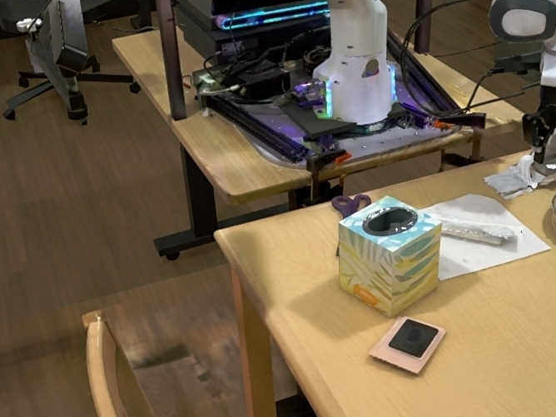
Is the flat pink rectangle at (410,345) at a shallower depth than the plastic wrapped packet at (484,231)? yes
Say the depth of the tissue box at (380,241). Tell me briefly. It's about 121 cm away.
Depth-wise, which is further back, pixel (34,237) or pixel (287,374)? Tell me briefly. My answer is pixel (34,237).
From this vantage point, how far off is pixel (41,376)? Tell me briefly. Depth: 229 cm.
